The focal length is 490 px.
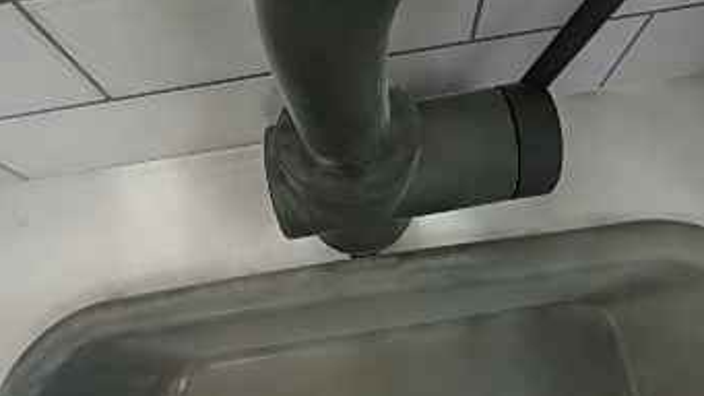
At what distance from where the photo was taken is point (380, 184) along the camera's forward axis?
0.353 feet

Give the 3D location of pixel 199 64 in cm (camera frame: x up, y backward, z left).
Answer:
(3.4, -12.9, 3.9)

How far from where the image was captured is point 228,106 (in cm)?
14.8

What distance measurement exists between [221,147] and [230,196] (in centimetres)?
1.8

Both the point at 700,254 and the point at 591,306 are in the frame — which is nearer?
the point at 700,254

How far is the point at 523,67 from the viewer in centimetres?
15.0

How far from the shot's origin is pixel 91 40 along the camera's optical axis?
116mm

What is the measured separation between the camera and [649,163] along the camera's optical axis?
15.8cm

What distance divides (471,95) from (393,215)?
0.036m

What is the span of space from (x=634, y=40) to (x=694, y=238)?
0.061 meters

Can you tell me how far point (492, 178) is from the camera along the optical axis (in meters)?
0.122

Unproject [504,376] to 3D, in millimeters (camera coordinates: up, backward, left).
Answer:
(-74, -197, -64)

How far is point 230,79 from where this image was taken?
13.6 cm

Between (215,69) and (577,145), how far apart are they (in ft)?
0.377

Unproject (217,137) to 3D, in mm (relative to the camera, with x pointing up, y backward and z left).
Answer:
(19, -164, 44)

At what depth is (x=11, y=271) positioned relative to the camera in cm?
16.1

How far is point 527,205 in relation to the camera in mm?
156

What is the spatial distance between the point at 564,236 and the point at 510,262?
1.9 cm

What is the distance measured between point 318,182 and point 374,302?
5.8cm
